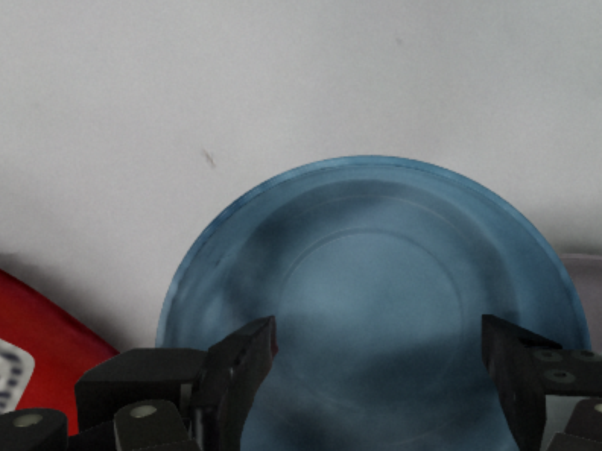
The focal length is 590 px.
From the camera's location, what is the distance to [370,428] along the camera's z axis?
0.206m

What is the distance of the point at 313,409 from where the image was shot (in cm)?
20.7

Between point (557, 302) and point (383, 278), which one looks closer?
point (557, 302)

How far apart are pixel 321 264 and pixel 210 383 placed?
0.081 meters

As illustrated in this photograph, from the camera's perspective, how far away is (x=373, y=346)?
0.200m

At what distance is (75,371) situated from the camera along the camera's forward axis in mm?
288

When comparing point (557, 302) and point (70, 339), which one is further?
point (70, 339)

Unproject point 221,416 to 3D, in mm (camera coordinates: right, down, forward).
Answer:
(-15, 39, 123)

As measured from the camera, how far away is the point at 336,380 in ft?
0.668

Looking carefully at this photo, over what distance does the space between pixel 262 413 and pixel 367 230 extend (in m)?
0.071

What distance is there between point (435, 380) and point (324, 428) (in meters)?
0.042

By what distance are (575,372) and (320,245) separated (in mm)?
94

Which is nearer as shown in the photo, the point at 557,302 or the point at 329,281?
the point at 557,302

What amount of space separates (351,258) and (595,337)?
18.2 cm

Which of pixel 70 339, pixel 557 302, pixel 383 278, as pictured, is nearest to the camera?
pixel 557 302

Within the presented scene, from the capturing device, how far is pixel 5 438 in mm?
99

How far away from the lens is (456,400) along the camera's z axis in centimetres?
20.1

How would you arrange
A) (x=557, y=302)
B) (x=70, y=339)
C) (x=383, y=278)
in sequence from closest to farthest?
(x=557, y=302) < (x=383, y=278) < (x=70, y=339)

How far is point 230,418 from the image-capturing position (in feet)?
0.425

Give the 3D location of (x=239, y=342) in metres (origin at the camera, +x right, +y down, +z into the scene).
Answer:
(-0.015, 0.029, 0.151)

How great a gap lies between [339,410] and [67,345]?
14.8 cm

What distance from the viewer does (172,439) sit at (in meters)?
0.096

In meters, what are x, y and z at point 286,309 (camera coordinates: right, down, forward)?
(-0.004, 0.028, 0.202)
